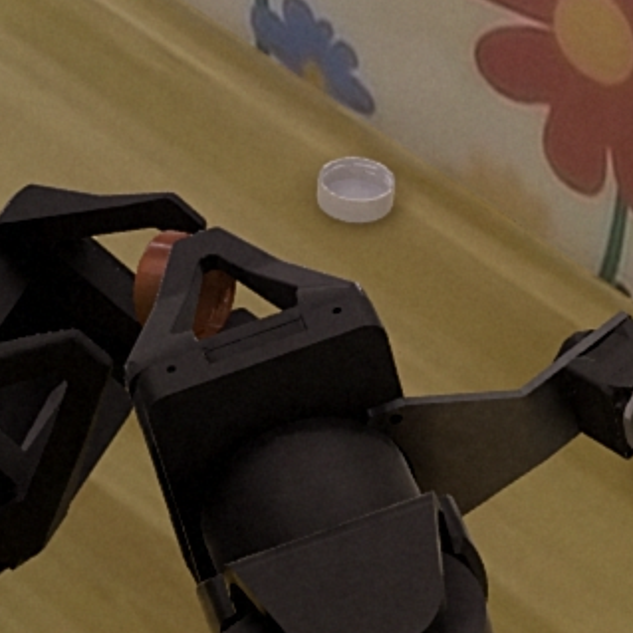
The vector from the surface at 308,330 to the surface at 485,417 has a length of 2.2 in.
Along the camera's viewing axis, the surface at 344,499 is 40.6 in out.
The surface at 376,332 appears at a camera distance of 41.2 in.
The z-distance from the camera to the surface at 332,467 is 41.0 in.
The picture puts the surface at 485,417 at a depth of 42.1 in.
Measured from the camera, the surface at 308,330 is 41.2 in away.
